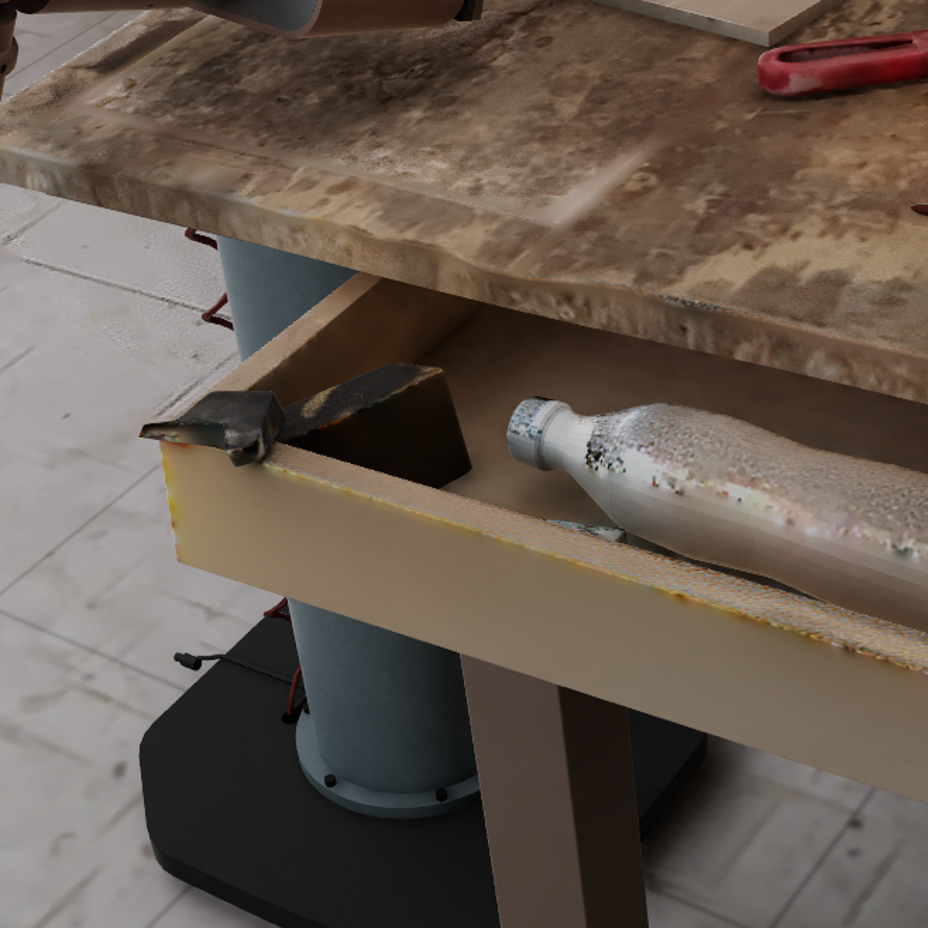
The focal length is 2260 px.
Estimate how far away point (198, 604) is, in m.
2.238
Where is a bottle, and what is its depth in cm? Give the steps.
Position in the image: (927, 529)
Opposite edges: (792, 586), (831, 452)
Span in the image = √((831 − 792)² + (586 − 452)²) = 140 px
True span ≈ 5.2 cm
Distance = focal length × true span / span in the image = 2260 × 5.2 / 140 = 83.9 cm
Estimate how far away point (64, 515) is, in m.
2.401
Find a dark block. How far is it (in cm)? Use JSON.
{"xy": [389, 425], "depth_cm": 93.5}
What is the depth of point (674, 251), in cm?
91.5
